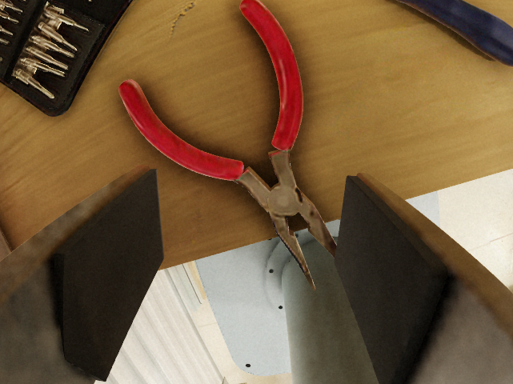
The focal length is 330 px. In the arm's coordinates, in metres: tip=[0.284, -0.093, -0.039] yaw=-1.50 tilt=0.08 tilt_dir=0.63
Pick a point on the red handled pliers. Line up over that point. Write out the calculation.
Red handled pliers: at (288, 78)
Spot straight below the gripper: (256, 188)
Offset right in the picture: about 0.010 m
Offset up in the picture: about 0.042 m
Picture right, in the arm's axes = (cos(yaw), sin(yaw)) = (cos(-1.50), sin(-1.50)) = (0.071, -0.997)
Picture up, in the arm's axes = (-sin(yaw), cos(yaw)) = (0.997, 0.071)
Move = offset right * picture right + offset up * picture up = 0.010 * (0.071, -0.997) + 0.042 * (0.997, 0.071) = (0.043, -0.007) m
Goal = tip + move = (0.284, -0.093) + (0.043, -0.007) = (0.327, -0.100) m
Length of the move = sqrt(0.043^2 + (-0.007)^2) = 0.044 m
Already lined up (within 0.02 m)? 0.044 >= 0.02, so no
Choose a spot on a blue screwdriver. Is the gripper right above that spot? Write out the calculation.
Blue screwdriver: at (506, 39)
Spot straight below the gripper: (256, 188)
Offset right in the picture: about 0.099 m
Offset up in the picture: about 0.075 m
Picture right, in the arm's axes = (cos(yaw), sin(yaw)) = (cos(-1.50), sin(-1.50)) = (0.071, -0.997)
Picture up, in the arm's axes = (-sin(yaw), cos(yaw)) = (0.997, 0.071)
Move = offset right * picture right + offset up * picture up = 0.099 * (0.071, -0.997) + 0.075 * (0.997, 0.071) = (0.082, -0.093) m
Goal = tip + move = (0.284, -0.093) + (0.082, -0.093) = (0.366, -0.186) m
Length of the move = sqrt(0.082^2 + (-0.093)^2) = 0.124 m
Lined up (within 0.02 m)? 0.124 >= 0.02, so no
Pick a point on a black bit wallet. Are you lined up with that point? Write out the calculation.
Black bit wallet: at (14, 2)
Spot straight below the gripper: (256, 188)
Offset right in the picture: about -0.124 m
Offset up in the picture: about 0.096 m
Picture right, in the arm's axes = (cos(yaw), sin(yaw)) = (cos(-1.50), sin(-1.50)) = (0.071, -0.997)
Picture up, in the arm's axes = (-sin(yaw), cos(yaw)) = (0.997, 0.071)
Move = offset right * picture right + offset up * picture up = -0.124 * (0.071, -0.997) + 0.096 * (0.997, 0.071) = (0.087, 0.130) m
Goal = tip + move = (0.284, -0.093) + (0.087, 0.130) = (0.371, 0.037) m
Length of the move = sqrt(0.087^2 + 0.130^2) = 0.156 m
Lined up (within 0.02 m)? 0.156 >= 0.02, so no
